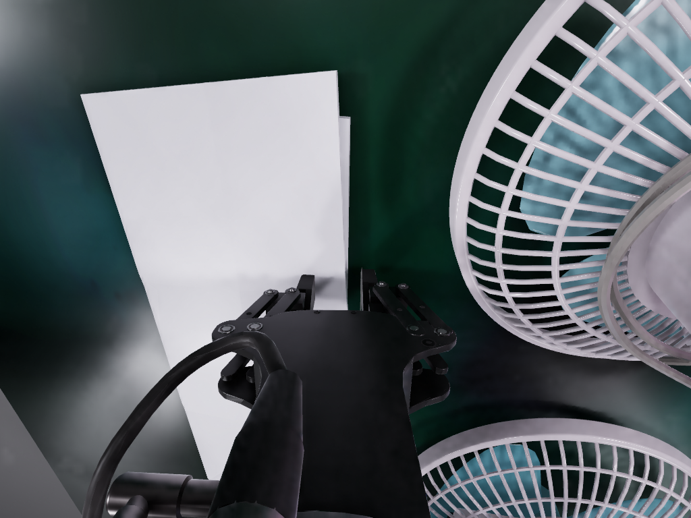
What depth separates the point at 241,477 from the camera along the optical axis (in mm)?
37

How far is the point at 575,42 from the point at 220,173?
0.150 meters

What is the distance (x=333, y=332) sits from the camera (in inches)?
5.45

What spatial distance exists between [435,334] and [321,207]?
86 millimetres

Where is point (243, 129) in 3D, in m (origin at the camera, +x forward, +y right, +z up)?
(0.173, -0.047, 0.060)

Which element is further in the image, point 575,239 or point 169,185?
point 169,185

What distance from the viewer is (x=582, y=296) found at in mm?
154

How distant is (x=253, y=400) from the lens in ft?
0.443

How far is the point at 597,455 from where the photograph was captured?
217 millimetres

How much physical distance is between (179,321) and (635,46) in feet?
0.830

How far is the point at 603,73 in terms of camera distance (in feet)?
0.399

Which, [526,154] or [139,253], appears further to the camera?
[139,253]

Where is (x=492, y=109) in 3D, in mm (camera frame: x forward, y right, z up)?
(127, 50, 51)

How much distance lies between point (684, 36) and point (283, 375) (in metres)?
0.160

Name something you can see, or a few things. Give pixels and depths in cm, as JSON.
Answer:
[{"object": "white desk fan", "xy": [473, 494], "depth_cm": 26.2}]

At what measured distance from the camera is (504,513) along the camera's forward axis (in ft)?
0.884

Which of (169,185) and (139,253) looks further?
(139,253)

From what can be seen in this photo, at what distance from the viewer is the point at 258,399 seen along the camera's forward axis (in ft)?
0.163
